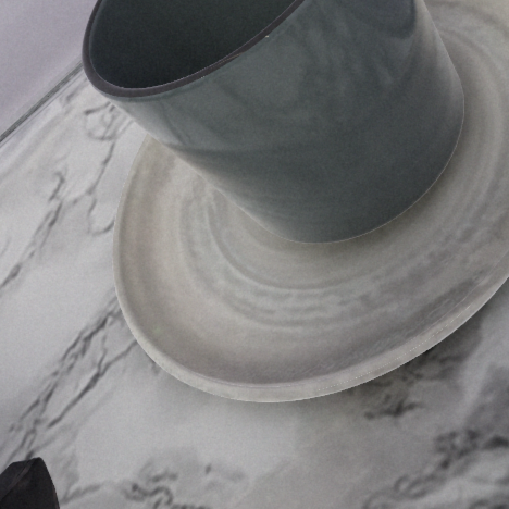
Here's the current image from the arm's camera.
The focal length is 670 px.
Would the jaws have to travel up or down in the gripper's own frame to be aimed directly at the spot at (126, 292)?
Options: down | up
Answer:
down
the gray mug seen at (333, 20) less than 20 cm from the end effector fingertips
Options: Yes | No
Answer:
Yes
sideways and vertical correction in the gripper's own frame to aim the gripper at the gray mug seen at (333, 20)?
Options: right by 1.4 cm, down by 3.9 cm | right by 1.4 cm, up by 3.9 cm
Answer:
right by 1.4 cm, up by 3.9 cm
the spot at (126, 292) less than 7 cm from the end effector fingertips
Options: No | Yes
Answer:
No
